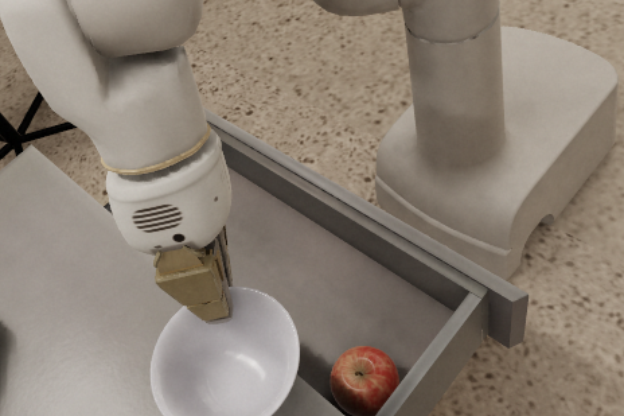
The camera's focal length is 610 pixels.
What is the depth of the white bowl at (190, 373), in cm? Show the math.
True size ≈ 12.2 cm
Edge pixels: (153, 395), (298, 335)
Size in pixels = sqrt((298 - 153)^2 + (395 - 335)^2) = 157 px
Depth = focal length * true size / size in pixels = 610 * 12.2 / 157 = 47.4 cm
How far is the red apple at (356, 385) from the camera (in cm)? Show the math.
True size ≈ 7.7 cm
Edge pixels: (341, 406), (383, 352)
Size in pixels = sqrt((383 - 341)^2 + (406 - 352)^2) = 68 px
Depth = focal length * true size / size in pixels = 610 * 7.7 / 68 = 69.1 cm
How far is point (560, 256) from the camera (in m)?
1.374
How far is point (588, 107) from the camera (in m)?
1.298
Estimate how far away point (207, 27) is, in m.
2.234
